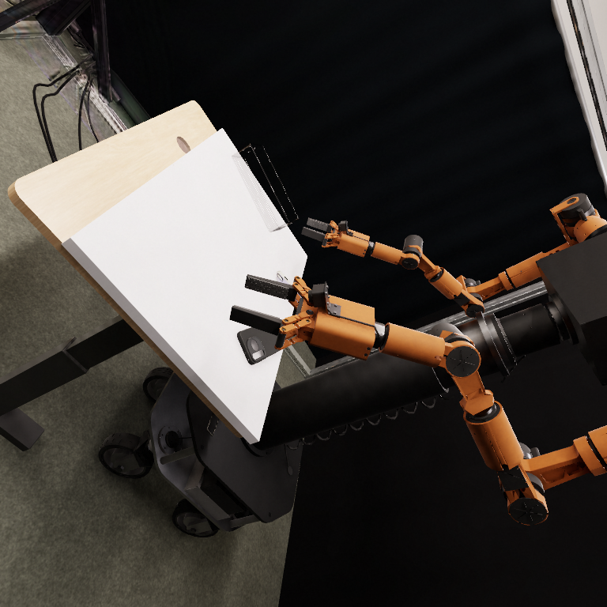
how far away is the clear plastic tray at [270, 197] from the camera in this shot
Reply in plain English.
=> The clear plastic tray at [270, 197] sits about 1.27 meters away.
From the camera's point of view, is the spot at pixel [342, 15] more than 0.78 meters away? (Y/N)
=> Y
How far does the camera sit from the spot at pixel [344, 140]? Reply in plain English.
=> Around 2.23 meters.
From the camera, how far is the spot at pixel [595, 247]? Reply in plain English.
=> The spot at pixel [595, 247] sits about 0.98 meters away.
